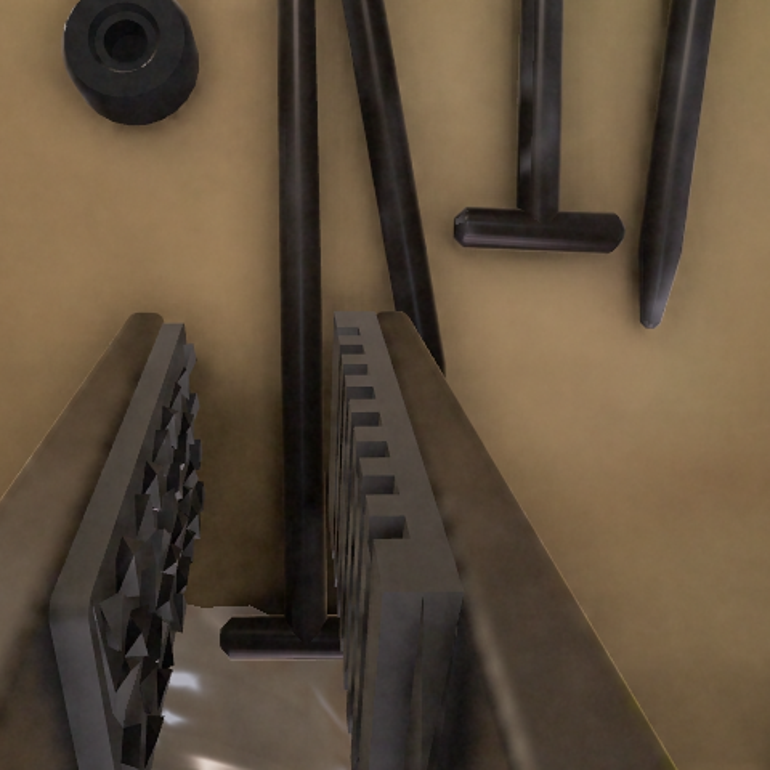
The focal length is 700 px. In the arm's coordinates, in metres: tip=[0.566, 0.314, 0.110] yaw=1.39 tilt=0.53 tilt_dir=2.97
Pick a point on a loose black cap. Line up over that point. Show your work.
Loose black cap: pixel (106, 40)
Where the gripper would land: (272, 419)
Offset right in the image: about -0.019 m
Offset up in the image: about 0.044 m
Image right, in the arm's axes = (cos(yaw), sin(yaw)) = (cos(1.39), sin(1.39)) = (0.180, 0.984)
Image up, in the arm's axes = (-sin(yaw), cos(yaw)) = (-0.984, 0.180)
Move = offset right * image right + offset up * image up = -0.019 * (0.180, 0.984) + 0.044 * (-0.984, 0.180) = (-0.047, -0.011) m
Target = tip + move = (0.566, 0.314) + (-0.047, -0.011) = (0.519, 0.303) m
Distance to move = sqrt((-0.047)^2 + (-0.011)^2) = 0.048 m
Already lined up (within 0.02 m)? 0.048 >= 0.02, so no
